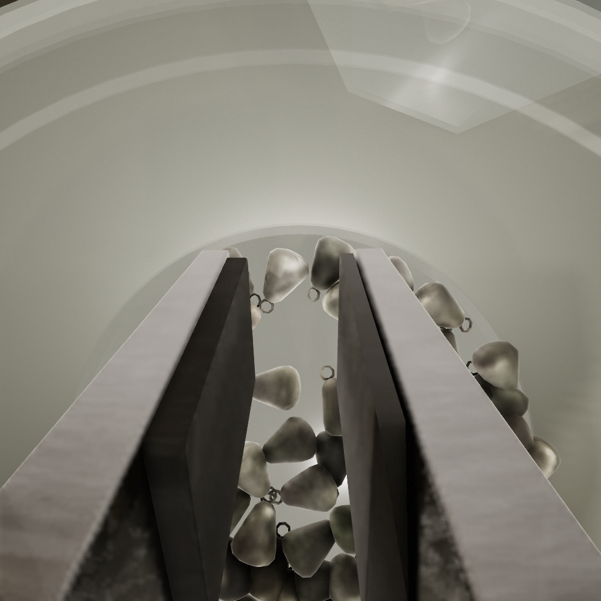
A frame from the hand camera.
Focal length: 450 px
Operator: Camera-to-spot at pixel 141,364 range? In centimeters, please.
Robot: 4.0 cm.
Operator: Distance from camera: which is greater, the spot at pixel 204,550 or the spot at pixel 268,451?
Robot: The spot at pixel 268,451.
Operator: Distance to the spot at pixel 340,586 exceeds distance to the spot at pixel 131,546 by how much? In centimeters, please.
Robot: 5.6 cm.
